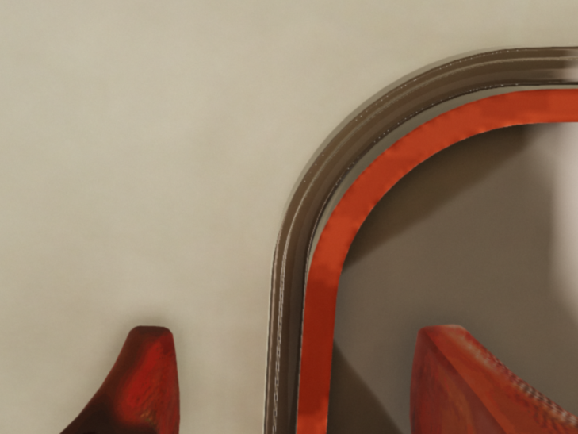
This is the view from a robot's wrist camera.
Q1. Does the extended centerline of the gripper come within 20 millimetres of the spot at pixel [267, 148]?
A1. No

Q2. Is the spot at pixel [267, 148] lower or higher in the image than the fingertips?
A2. Higher

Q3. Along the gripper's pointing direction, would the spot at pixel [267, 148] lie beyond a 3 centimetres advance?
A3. No

